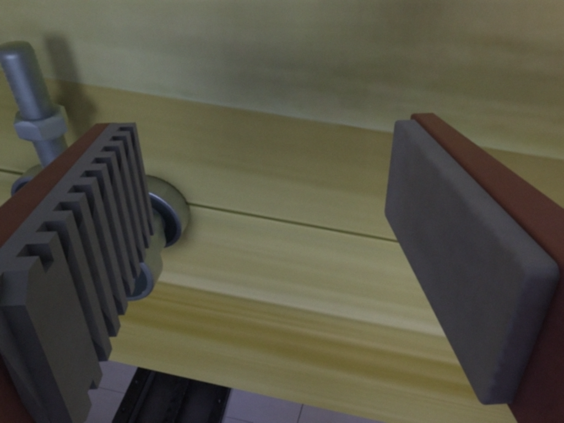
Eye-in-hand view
Tell me the distance from the viewpoint to the spot at pixel (241, 48). Give it in centimeters. Roughly is fine. Return JSON.
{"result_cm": 15}
How much extra distance from the camera does the spot at pixel (163, 188) have compared with the spot at pixel (257, 76), in centimeters? Roughly is fine. Return JSON.
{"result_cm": 3}
I need the actual distance from the spot at pixel (241, 48) to the spot at pixel (163, 188), not the on-screen one. Give it in centimeters. Roughly is fine. Return JSON.
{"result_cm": 7}
Which one is more distant from the lens: the spot at pixel (448, 247) or the spot at pixel (345, 220)? Return JSON.
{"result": "spot at pixel (345, 220)"}
How far does the spot at pixel (448, 247) sit from the spot at pixel (257, 76), in centimeters? Roughly is fine. Return JSON.
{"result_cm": 12}
Find out if the spot at pixel (418, 332) is farther than 11cm from the camera
Return JSON.
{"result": true}
Estimate the real-world distance between the spot at pixel (345, 220) and the spot at pixel (418, 332). Give it in centimeters. Roughly is fine. Return JSON.
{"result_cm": 8}
